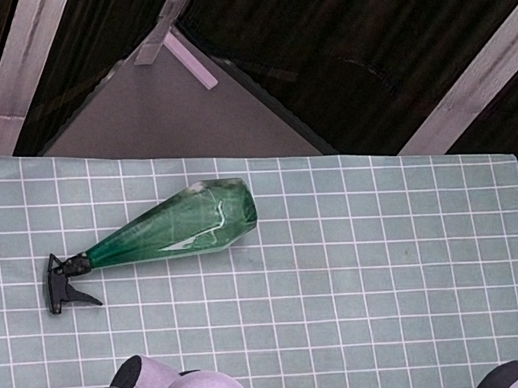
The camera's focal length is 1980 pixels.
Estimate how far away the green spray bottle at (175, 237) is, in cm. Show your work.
Physical size ≈ 8.1 cm
Endpoints: (156, 205), (186, 256)
Size in the image = √((186 − 156)² + (256 − 205)²) = 59 px
Distance from the camera = focal length × physical size ÷ size in the image = 1980 × 8.1 ÷ 59 = 271.8 cm
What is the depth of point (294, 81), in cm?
346.5
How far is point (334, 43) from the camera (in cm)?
330.9
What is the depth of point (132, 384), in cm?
240.6
